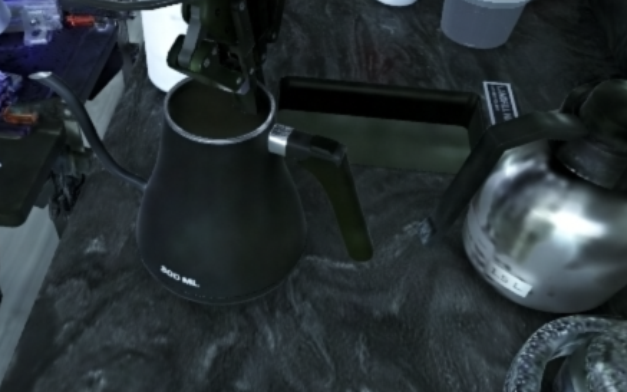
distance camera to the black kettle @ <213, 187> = 43.7 cm
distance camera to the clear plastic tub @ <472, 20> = 79.6 cm
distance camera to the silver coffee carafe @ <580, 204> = 47.1 cm
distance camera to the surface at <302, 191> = 62.3 cm
